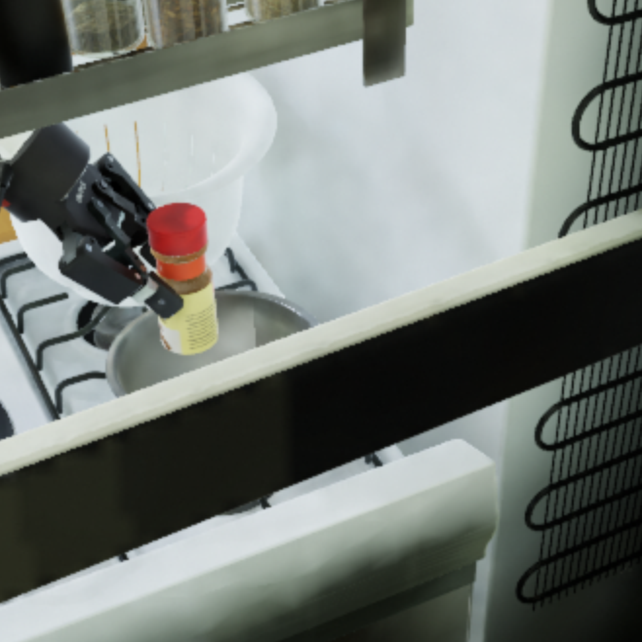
Comparing pixel 160,116 with the seasoning jar at pixel 198,328, the object at greater depth is pixel 160,116.
From the lens, pixel 281,381 is about 86.9 cm away.
Pixel 373,381 sits 90.9 cm from the camera.
A straight line from pixel 219,182 to the seasoning jar at pixel 198,328 would be 15.5 cm long.
When pixel 252,371 and pixel 219,182 are compared by camera distance, the farther is pixel 219,182.
Pixel 118,539 appears at a camera distance of 87.7 cm.
The z-distance from the camera to pixel 471,319 is 92.1 cm.
